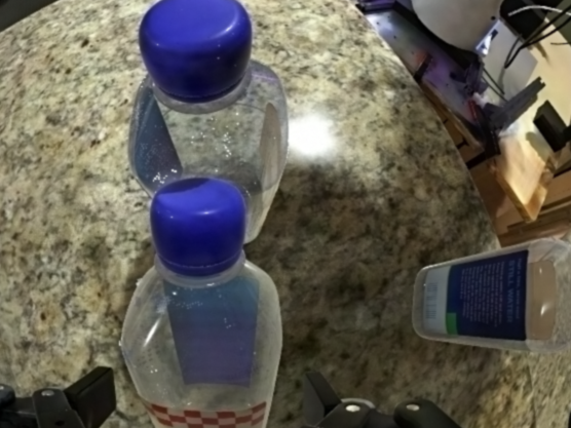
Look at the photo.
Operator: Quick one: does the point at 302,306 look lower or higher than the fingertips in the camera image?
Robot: Higher.
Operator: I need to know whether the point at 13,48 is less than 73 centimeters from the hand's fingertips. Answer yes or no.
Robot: Yes.
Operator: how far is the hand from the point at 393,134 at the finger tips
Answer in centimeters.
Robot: 25.8
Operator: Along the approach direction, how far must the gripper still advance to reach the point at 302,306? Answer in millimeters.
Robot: 90
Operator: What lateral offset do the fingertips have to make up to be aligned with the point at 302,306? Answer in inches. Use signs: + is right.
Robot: +2.4
